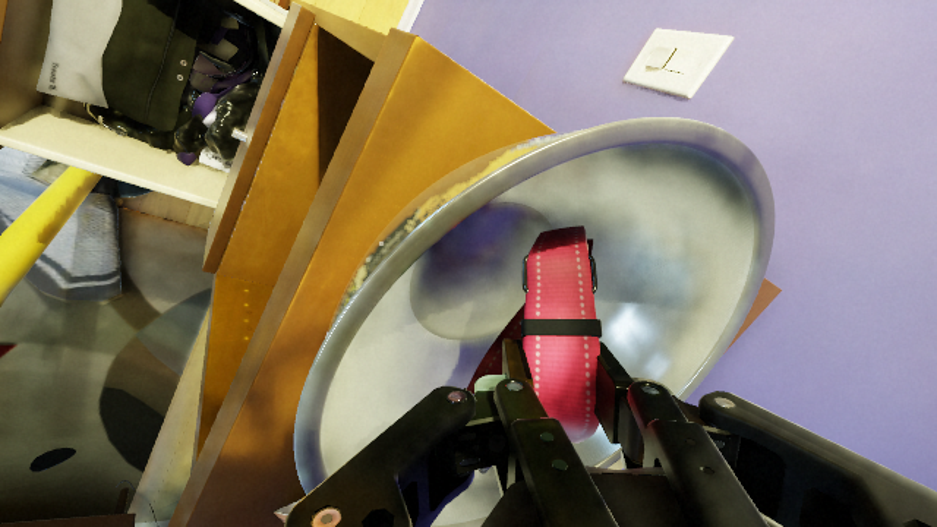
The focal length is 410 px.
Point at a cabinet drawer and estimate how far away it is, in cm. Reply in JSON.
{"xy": [280, 72], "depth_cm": 45.9}
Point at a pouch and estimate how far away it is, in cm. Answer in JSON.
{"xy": [123, 35], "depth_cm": 55.2}
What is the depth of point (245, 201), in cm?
50.5
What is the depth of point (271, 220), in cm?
53.0
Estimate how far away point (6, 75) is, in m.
0.482
